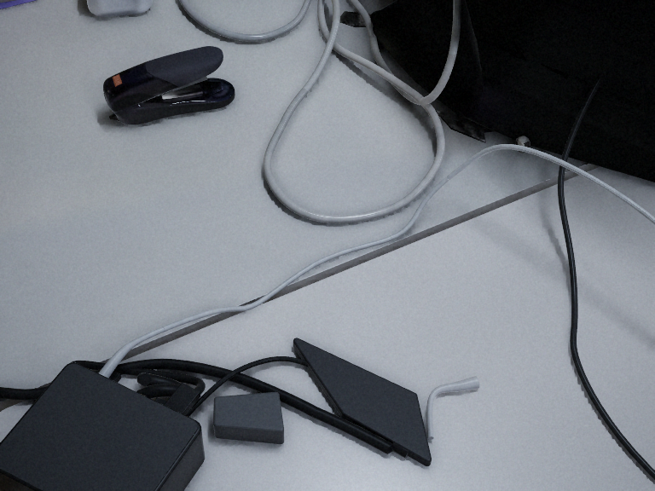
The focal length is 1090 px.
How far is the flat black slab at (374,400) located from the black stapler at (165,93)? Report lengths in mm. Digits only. 409
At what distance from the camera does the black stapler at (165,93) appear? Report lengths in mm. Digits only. 1113
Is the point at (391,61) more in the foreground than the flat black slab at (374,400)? no
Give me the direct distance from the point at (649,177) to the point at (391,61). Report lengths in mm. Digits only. 305
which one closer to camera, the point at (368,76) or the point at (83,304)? point at (83,304)
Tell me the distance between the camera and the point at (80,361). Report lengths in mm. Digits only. 924
